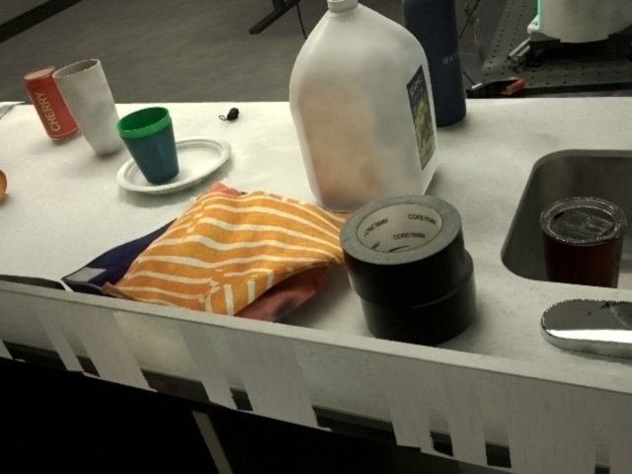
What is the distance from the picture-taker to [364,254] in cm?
61.4

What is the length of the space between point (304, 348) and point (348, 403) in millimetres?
65

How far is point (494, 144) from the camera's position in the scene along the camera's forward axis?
93.3cm

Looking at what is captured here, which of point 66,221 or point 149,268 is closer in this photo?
point 149,268

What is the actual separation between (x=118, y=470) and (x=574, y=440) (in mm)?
616

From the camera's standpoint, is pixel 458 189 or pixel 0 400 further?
pixel 0 400

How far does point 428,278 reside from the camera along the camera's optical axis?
0.60 m

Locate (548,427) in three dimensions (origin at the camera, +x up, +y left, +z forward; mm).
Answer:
(-132, -162, 486)

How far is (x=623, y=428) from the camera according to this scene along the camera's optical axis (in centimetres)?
45.7

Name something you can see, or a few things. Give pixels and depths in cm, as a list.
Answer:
- white cup (98, 119): 113.8 cm
- white plate (203, 156): 109.3 cm
- white plastic jug (382, 85): 74.7 cm
- blue cup (160, 144): 100.7 cm

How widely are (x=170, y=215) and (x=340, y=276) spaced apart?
30.9 cm

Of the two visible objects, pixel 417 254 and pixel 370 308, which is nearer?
pixel 417 254

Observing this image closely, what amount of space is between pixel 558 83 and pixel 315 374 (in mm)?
732

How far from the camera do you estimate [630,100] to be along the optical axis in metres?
0.95

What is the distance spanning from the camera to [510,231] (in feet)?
2.53

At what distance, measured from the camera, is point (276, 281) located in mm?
692

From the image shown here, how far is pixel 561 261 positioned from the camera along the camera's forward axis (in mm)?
759

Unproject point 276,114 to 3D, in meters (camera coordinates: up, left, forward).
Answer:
(0.207, 0.066, 1.174)
